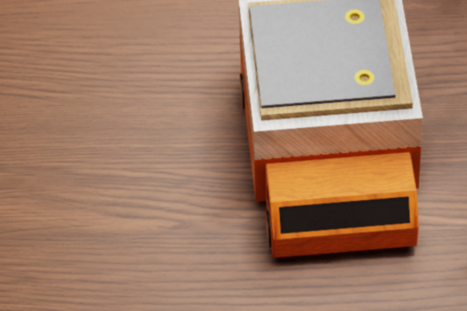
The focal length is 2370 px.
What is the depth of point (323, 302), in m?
2.183
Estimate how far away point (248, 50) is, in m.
2.229
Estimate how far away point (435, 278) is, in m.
2.201
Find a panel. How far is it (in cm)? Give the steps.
Location: (298, 35)
Edge pixels: (255, 57), (387, 46)
Apparent size = sqrt((387 - 255)^2 + (57 - 46)^2) = 132 px
Real size ≈ 12.4 cm
Depth = focal length * real size / apparent size = 2370 * 12.4 / 132 = 222.6 cm
